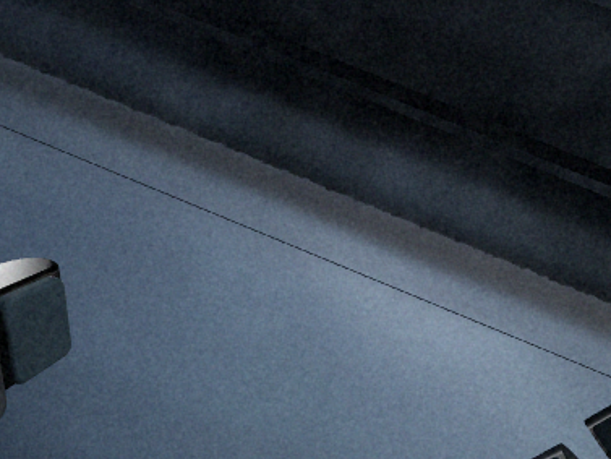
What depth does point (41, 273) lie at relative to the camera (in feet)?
0.34

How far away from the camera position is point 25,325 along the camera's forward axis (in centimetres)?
9.5

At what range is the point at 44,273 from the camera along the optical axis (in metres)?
0.10

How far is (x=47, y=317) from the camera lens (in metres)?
0.10

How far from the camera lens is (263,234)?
333 mm

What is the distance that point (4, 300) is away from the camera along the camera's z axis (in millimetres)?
91

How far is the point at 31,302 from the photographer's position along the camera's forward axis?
0.10 metres

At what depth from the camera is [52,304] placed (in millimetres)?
103
